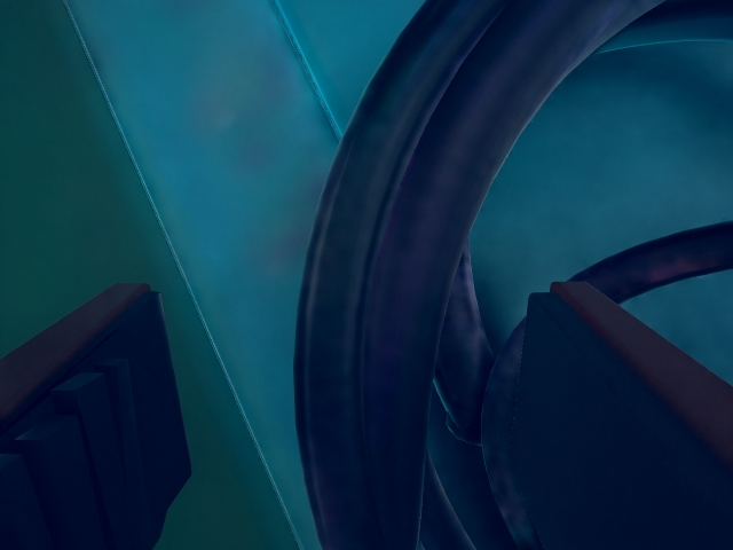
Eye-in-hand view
depth of the surface at (x=20, y=277)
Answer: Roughly 13.3 cm.
depth of the surface at (x=39, y=363)
Answer: Roughly 4.1 cm.
depth of the surface at (x=655, y=454)
Answer: Roughly 3.3 cm.
